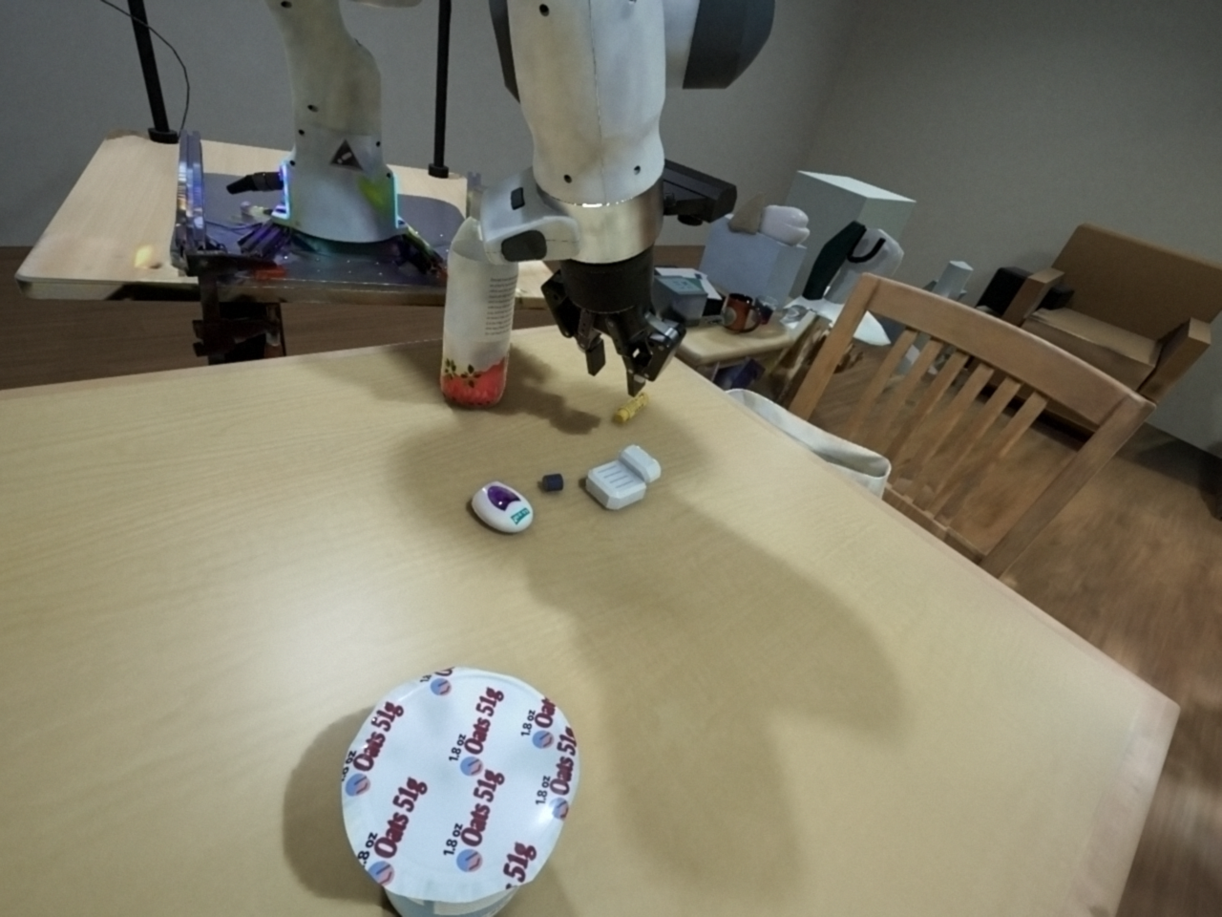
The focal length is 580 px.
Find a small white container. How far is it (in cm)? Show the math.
Location: (503, 515)
Edge pixels: (482, 488), (523, 529)
Span in the image = sqrt((523 - 482)^2 + (529 - 488)^2) = 58 px
Real span: about 4.8 cm
Distance = focal length * real span / span in the image = 580 * 4.8 / 58 = 48.0 cm
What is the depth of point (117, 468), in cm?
43.6
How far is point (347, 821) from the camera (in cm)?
21.7
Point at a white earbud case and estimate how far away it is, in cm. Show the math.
Location: (628, 478)
Edge pixels: (595, 496), (654, 459)
Span in the image = sqrt((654 - 595)^2 + (496 - 459)^2) = 70 px
Real span: about 6.4 cm
Distance = focal length * real span / span in the image = 580 * 6.4 / 70 = 53.0 cm
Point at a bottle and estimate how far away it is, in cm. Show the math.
Location: (477, 321)
Edge pixels: (445, 310), (512, 314)
Span in the image = sqrt((512 - 445)^2 + (314 - 310)^2) = 67 px
Real span: about 6.4 cm
Distance = focal length * real span / span in the image = 580 * 6.4 / 67 = 55.4 cm
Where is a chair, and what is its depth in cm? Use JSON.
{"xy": [1080, 380], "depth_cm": 85.5}
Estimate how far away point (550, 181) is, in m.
0.365
